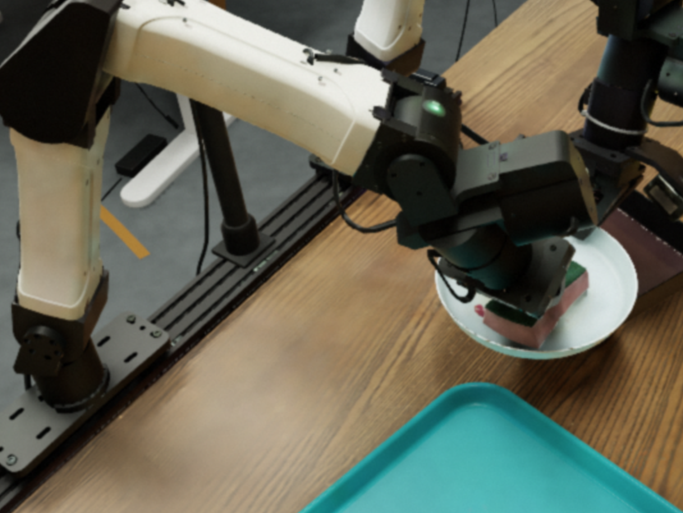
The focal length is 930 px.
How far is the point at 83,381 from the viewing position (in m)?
0.882

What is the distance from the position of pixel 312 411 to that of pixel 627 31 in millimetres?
456

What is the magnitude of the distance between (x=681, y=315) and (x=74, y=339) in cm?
60.2

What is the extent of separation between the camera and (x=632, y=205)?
1.056m

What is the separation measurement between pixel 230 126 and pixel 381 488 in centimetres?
187.7

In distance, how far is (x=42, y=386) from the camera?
0.878 metres

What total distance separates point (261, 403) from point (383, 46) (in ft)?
1.358

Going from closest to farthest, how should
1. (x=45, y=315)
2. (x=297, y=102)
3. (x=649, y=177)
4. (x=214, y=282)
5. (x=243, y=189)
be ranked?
(x=297, y=102), (x=45, y=315), (x=214, y=282), (x=649, y=177), (x=243, y=189)

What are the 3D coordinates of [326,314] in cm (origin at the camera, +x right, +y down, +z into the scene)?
(-1.6, 6.3, 101.4)

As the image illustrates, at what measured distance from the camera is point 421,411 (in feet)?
2.889

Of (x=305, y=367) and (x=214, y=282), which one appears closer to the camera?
(x=305, y=367)

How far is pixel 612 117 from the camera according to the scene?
2.717 ft

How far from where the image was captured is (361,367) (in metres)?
0.953

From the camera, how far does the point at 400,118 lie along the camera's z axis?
632mm

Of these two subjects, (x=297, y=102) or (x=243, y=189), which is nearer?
(x=297, y=102)

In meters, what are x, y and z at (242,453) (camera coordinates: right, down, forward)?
(-0.094, 0.188, 0.891)

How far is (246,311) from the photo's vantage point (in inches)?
40.55

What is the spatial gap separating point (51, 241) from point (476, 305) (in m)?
0.375

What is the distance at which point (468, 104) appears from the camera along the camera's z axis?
4.200 ft

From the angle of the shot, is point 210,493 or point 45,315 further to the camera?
point 210,493

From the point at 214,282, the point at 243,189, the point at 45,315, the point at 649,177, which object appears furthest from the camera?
the point at 243,189

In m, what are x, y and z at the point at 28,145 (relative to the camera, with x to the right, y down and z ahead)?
(-0.219, -0.078, 0.668)

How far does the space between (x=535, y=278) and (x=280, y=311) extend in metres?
0.365
